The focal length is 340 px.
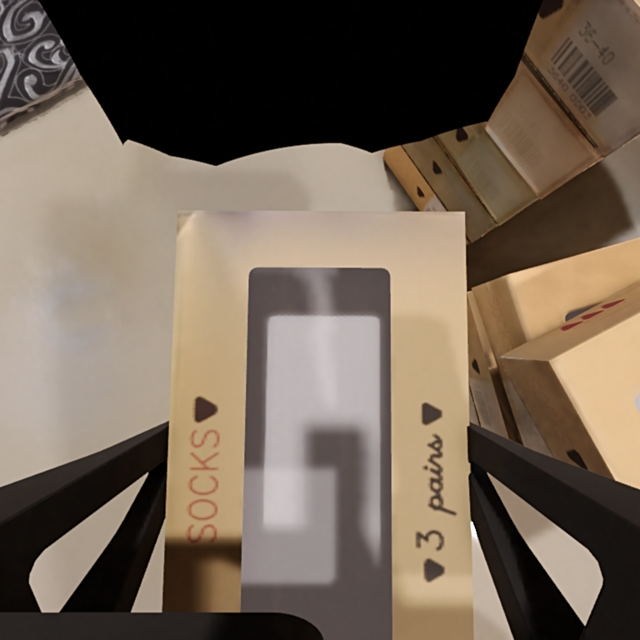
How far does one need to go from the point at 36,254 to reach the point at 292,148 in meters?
0.225

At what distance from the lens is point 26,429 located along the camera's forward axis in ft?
0.866

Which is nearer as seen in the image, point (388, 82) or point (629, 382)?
point (388, 82)

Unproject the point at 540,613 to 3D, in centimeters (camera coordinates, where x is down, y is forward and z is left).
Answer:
(7.0, 8.1, -5.3)

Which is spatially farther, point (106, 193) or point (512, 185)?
point (106, 193)

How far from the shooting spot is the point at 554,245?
0.264 metres

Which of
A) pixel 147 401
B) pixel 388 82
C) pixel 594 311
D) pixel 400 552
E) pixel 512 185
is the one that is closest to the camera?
pixel 388 82

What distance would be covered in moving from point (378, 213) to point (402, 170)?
0.167 meters

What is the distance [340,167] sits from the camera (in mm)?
272

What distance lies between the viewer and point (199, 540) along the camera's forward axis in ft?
0.342

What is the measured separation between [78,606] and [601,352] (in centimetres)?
17.2

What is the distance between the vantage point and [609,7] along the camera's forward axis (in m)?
0.098

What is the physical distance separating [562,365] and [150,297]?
0.269 meters

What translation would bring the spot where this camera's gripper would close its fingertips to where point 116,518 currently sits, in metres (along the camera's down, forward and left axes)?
(0.111, 0.137, 0.154)

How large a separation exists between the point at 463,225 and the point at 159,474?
12.6cm

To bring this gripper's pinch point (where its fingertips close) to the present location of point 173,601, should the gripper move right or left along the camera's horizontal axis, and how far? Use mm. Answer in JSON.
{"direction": "left", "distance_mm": 44}

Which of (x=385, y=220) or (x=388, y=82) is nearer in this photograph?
(x=388, y=82)

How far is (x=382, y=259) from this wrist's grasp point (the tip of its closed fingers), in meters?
0.064

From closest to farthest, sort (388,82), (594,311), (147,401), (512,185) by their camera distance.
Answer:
(388,82)
(594,311)
(512,185)
(147,401)

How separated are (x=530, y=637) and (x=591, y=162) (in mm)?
153

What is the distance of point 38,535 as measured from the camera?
2.38 inches

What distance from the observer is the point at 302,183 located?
272mm

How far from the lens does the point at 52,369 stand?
26.7 cm

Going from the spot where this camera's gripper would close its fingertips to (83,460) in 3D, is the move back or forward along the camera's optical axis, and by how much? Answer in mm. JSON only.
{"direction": "back", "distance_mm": 41}

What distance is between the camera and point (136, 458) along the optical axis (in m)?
0.089

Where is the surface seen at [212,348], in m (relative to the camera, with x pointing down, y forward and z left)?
(0.009, 0.108, 0.035)

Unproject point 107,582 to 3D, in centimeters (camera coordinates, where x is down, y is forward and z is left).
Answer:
(6.6, 8.5, 5.3)
